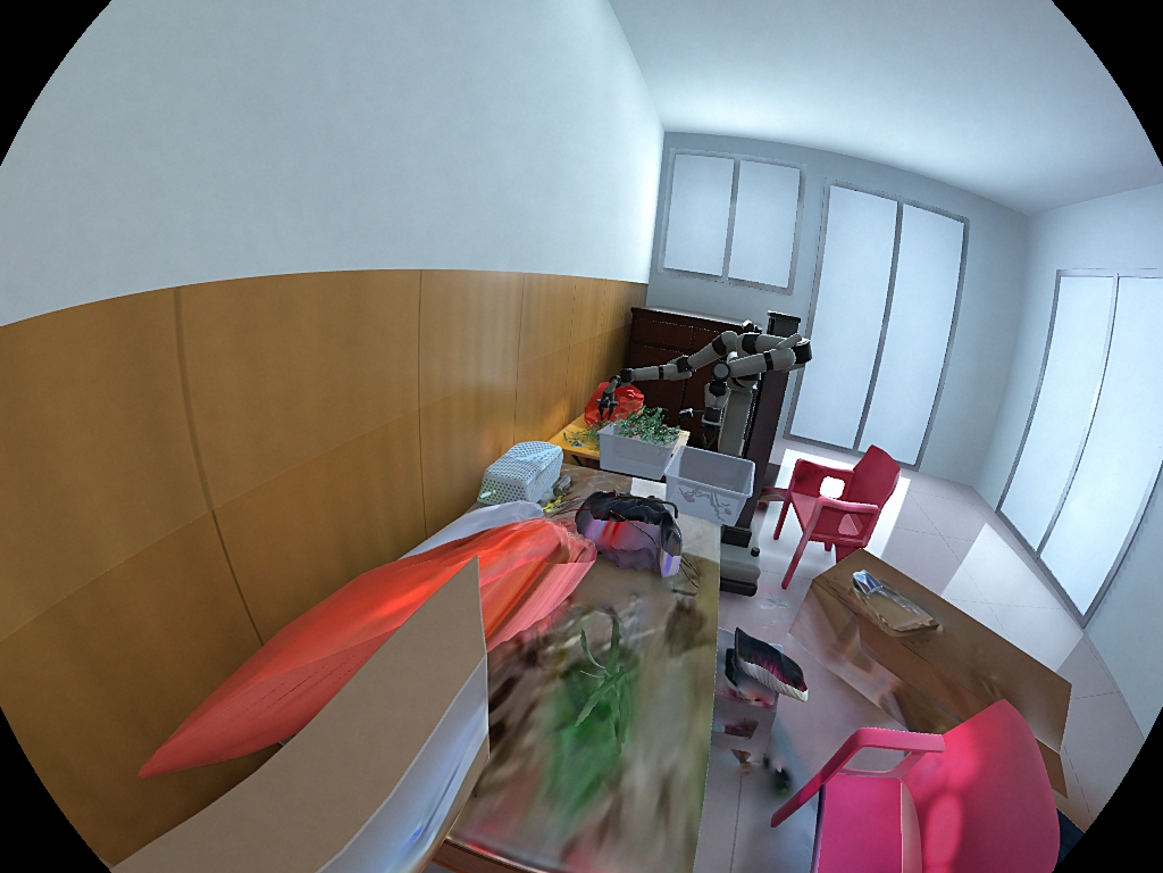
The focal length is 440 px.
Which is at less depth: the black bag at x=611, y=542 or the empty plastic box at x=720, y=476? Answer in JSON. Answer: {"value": "black bag"}
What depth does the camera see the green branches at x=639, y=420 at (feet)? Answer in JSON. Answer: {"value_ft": 5.7}
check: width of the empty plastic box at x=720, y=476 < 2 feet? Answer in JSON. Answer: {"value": true}
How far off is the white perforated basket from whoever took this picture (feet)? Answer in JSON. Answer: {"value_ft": 4.4}
